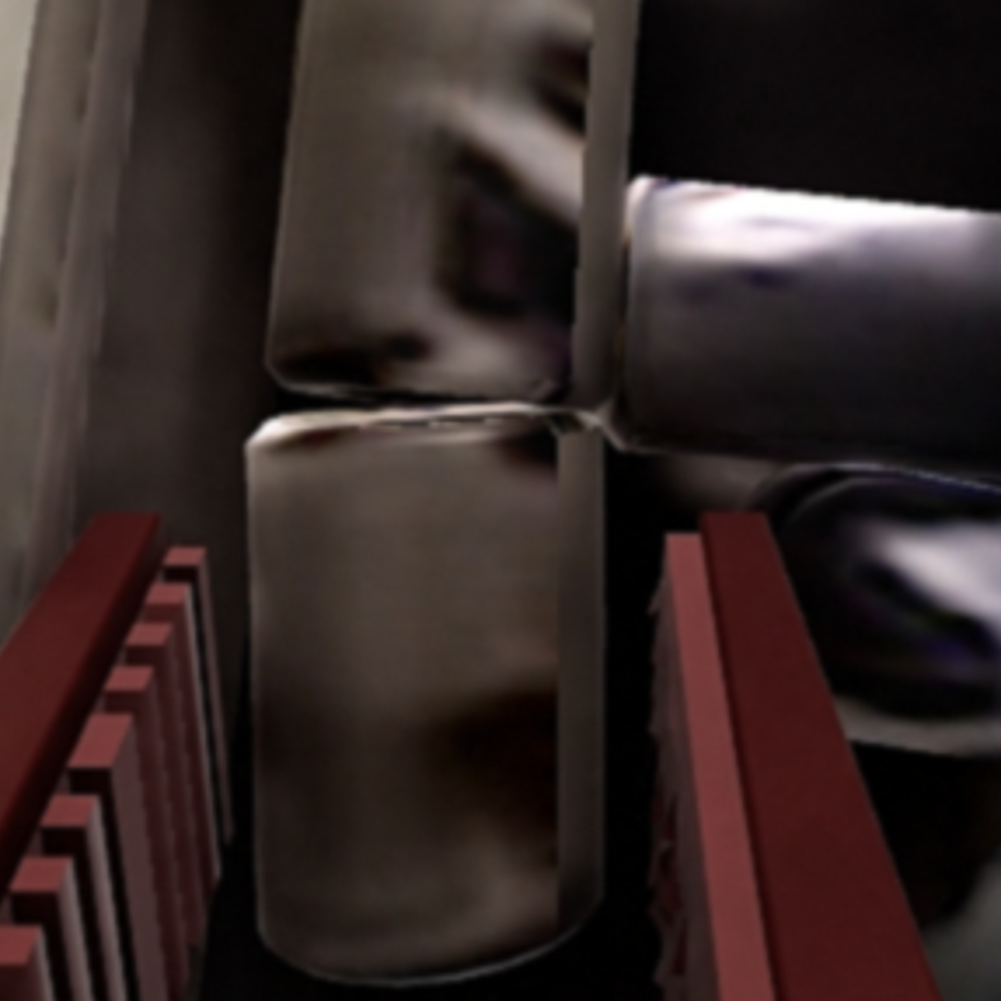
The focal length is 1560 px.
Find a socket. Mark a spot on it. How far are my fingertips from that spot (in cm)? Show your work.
Where the fingertips would meet: at (434, 679), depth ≈ 9.5 cm
Socket: at (378, 584), depth ≈ 8.8 cm
Ahead = object depth − fingertip depth = 8.8 − 9.5 = -0.7 cm
Right of the fingertips ≈ -0.3 cm
Down from the fingertips ≈ -0.7 cm
Straight-line distance = √(ahead² + right² + down²) = √((-0.7)² + (-0.3)² + (-0.7)²) = 1.0 cm
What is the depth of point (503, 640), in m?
0.089
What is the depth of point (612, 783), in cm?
11.5
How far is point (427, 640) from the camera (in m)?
0.088
